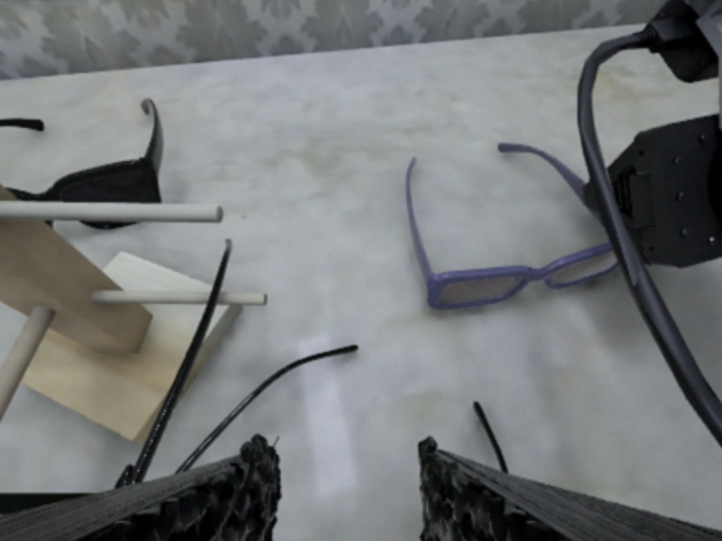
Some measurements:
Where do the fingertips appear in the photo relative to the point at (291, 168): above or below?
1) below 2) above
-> 1
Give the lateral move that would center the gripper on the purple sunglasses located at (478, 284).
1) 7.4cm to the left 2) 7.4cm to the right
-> 2
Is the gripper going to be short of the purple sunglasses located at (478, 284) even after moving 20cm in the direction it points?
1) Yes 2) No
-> 2
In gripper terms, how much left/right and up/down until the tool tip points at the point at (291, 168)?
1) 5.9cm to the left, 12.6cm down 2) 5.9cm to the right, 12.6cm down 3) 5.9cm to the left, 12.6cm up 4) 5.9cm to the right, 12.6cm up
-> 3
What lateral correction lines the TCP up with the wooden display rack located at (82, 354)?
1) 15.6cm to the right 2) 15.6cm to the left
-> 2
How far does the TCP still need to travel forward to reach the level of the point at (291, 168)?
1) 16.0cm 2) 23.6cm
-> 2
